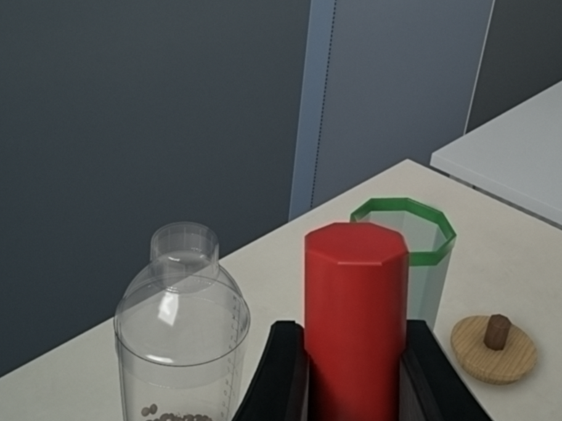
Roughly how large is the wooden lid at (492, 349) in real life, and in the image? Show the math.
True span: about 8.1 cm
Endpoints: (462, 319), (521, 378)
Apparent span = sqrt((521 - 462)^2 + (378 - 319)^2) = 83 px
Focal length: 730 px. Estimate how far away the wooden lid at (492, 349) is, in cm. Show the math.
Distance from the camera = focal length * true span / apparent span = 730 * 8.1 / 83 = 71.2 cm
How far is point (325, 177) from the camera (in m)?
1.492
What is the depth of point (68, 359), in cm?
67.3
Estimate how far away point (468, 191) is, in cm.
101.0
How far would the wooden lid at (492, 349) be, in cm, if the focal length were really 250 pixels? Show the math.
Distance from the camera = focal length * true span / apparent span = 250 * 8.1 / 83 = 24.4 cm
